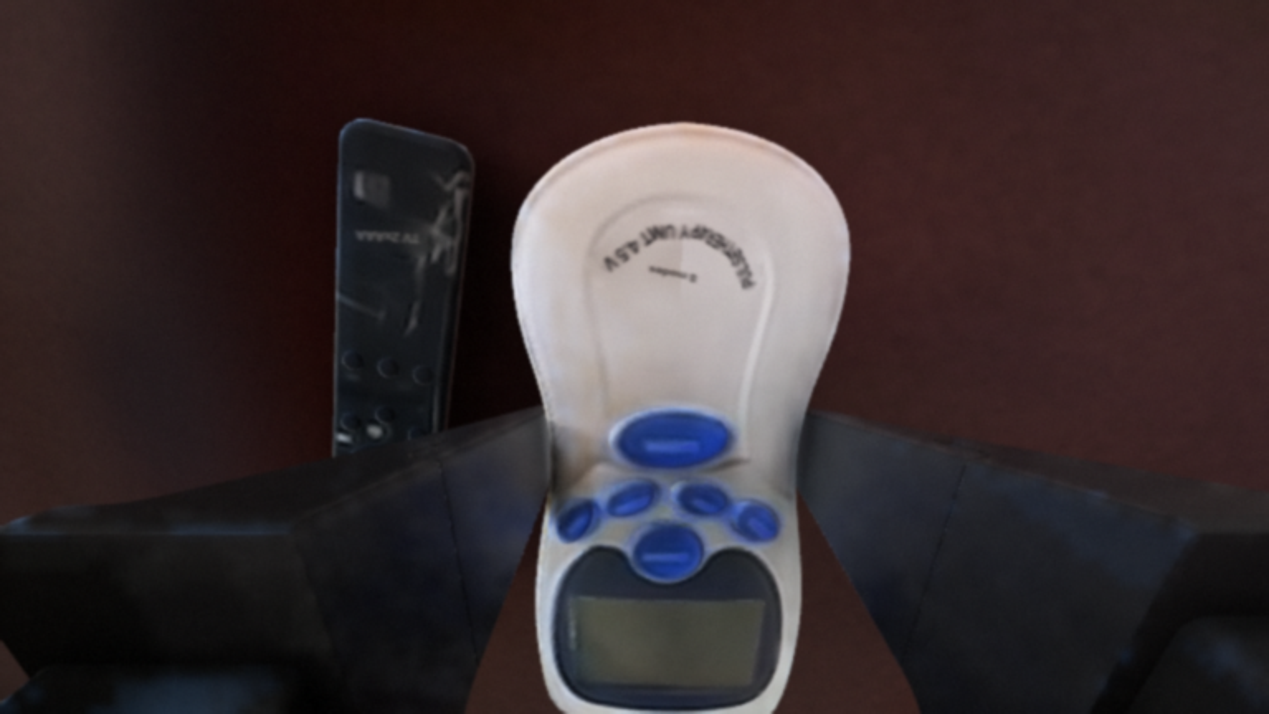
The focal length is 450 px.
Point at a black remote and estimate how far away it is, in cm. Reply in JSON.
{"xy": [413, 309], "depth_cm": 12.9}
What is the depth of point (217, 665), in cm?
4.0
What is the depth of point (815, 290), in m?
0.08
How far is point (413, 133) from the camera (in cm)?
11.6
